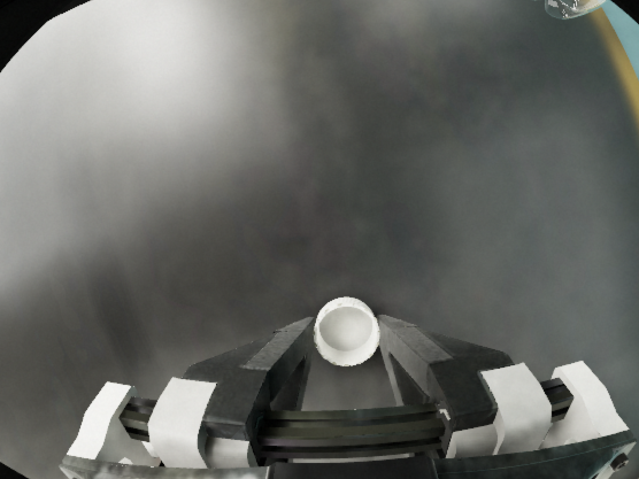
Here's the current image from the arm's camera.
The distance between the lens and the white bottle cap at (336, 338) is 164 mm.
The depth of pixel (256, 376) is 83 mm.
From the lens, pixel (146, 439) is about 78 mm away.
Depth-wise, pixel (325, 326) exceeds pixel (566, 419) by 94 mm.
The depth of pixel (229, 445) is 68 mm.
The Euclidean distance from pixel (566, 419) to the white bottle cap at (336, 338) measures 113 mm.
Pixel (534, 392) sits 65 mm from the camera.
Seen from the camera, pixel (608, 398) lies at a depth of 62 mm.
